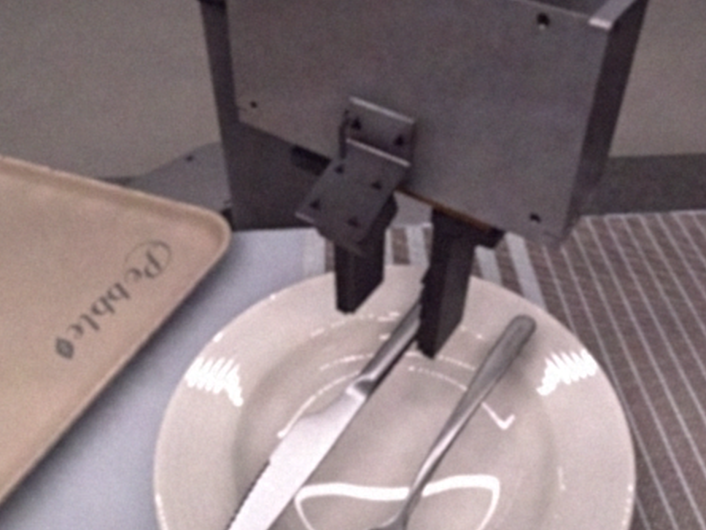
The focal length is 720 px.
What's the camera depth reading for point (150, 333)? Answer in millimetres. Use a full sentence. The camera sees point (150, 333) at a depth of 419 mm.
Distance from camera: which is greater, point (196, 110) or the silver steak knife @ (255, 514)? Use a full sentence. As for point (196, 110) and the silver steak knife @ (255, 514), the farther away is point (196, 110).
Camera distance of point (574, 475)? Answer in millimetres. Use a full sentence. From the viewpoint of this photo, point (574, 475) is 323 mm away.
